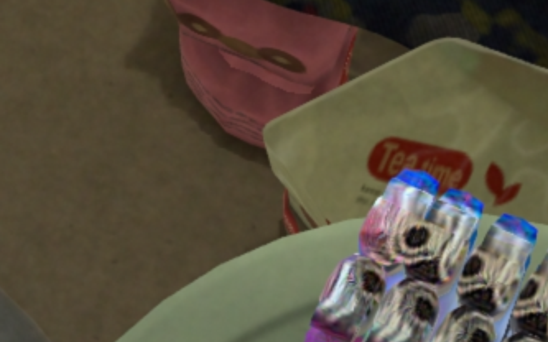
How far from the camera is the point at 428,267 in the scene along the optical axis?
287 mm

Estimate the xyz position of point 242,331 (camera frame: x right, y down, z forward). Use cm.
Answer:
(-0.8, 4.3, 36.6)

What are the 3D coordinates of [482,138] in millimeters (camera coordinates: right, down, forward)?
(100, -15, 660)

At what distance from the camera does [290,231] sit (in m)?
0.865

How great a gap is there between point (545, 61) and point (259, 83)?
185mm

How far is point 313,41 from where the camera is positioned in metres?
0.783

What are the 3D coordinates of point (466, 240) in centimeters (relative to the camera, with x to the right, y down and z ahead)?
(4.1, 1.5, 28.9)

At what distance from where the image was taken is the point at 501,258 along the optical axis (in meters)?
0.287

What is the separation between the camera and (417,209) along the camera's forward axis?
0.955 feet

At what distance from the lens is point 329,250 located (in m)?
0.374

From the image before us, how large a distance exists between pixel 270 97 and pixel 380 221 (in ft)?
1.834

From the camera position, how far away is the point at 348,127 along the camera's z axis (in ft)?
2.284

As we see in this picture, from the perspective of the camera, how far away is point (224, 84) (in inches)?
33.57

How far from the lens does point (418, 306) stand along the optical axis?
0.284 metres
